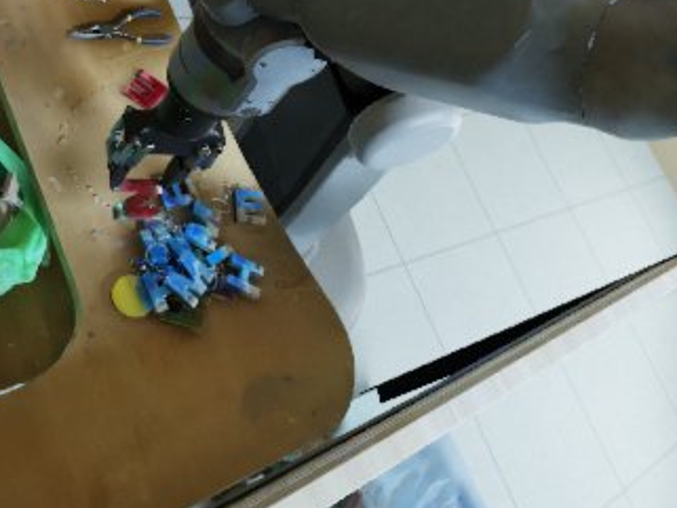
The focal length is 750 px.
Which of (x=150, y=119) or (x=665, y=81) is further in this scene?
(x=150, y=119)

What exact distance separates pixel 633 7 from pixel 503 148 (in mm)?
2138

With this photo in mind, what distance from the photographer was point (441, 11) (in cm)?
38.1

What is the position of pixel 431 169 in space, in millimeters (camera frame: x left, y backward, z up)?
(-277, -2204, 252)

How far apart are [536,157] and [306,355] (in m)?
1.86

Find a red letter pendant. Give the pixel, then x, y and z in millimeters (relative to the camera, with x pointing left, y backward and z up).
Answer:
(148,213), at (188, -746, 41)

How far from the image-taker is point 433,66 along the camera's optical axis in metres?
0.39

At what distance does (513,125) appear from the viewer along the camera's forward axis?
2.51 m

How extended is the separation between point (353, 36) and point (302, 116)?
61.9 centimetres

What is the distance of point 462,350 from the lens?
1.48 m

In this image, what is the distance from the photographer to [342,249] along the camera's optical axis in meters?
1.56

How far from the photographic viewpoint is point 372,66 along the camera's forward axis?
16.62 inches

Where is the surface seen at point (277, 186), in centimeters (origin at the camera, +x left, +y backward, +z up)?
(9.4, -115.9, 10.6)

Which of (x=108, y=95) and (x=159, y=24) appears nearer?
(x=108, y=95)

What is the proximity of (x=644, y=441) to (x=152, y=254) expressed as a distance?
1.92 meters

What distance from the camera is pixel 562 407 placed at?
83.28 inches

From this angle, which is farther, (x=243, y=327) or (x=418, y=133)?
(x=418, y=133)

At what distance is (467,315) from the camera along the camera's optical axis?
2.06 metres
